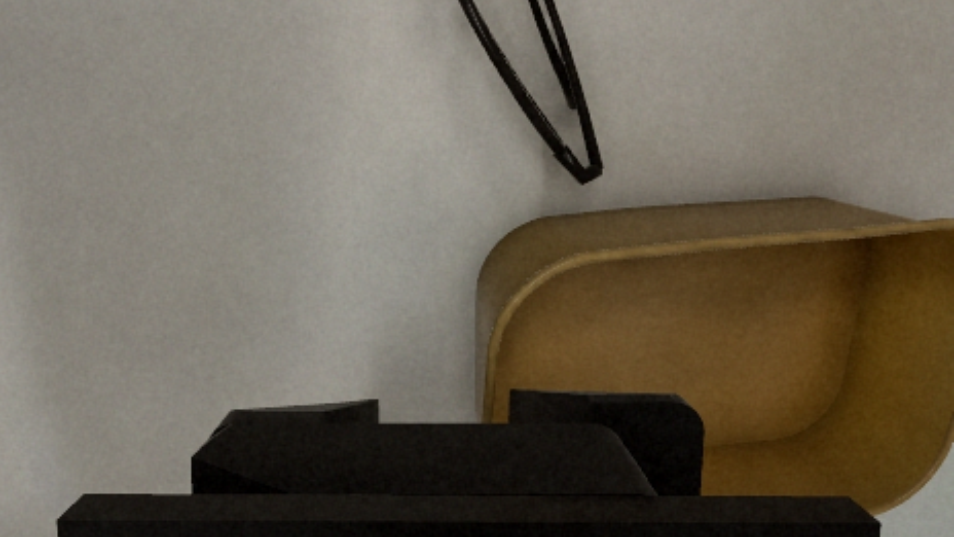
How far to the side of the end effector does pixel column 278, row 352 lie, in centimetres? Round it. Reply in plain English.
The lateral offset of pixel column 278, row 352 from the gripper fingertips is 6 centimetres to the left.

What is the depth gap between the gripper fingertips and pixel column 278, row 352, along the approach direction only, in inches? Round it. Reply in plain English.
Along the gripper's pointing direction, pixel column 278, row 352 lies ahead of the fingertips by 1 inch.

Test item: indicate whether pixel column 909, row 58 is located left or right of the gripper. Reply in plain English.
With the gripper as reference, pixel column 909, row 58 sits to the right.

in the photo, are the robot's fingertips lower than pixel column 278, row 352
Yes.

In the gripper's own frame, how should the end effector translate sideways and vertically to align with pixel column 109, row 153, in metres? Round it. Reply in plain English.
The sideways and vertical offset from the gripper's axis to pixel column 109, row 153 is 0.10 metres to the left and 0.08 metres up.

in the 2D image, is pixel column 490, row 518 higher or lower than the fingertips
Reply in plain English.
Pixel column 490, row 518 is lower in the 2D image.

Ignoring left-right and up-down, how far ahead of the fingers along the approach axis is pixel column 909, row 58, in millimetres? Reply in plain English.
The axial distance from the jaws to pixel column 909, row 58 is 44 millimetres.

